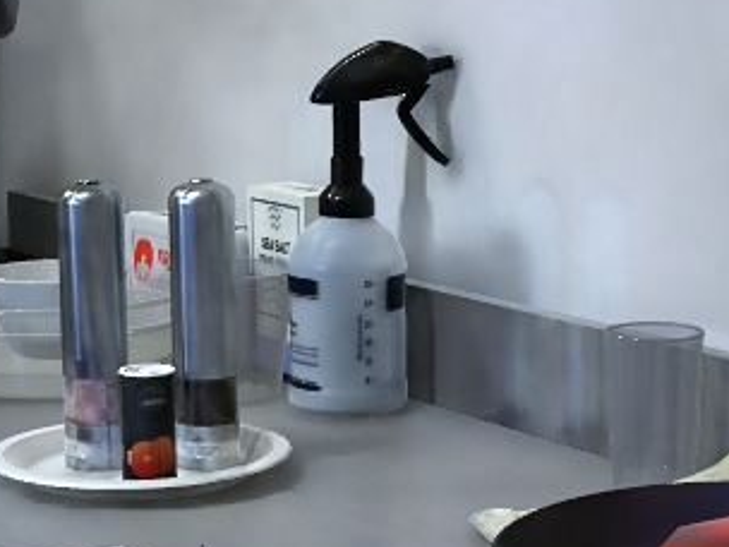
depth order the spot at (142, 137) vs the clear plastic round container at pixel (22, 365) - farther: The spot at (142, 137)
depth reading for the clear drinking glass at pixel (639, 413): 1.71 m
the spot at (624, 243) depth (from camera): 1.83 m
depth of the spot at (140, 495): 1.72 m
distance from camera to the spot at (641, 5): 1.79 m
the spot at (288, 502) z-depth: 1.72 m
camera depth of the spot at (293, 193): 2.11 m
the spot at (526, 181) z-depth: 1.93 m
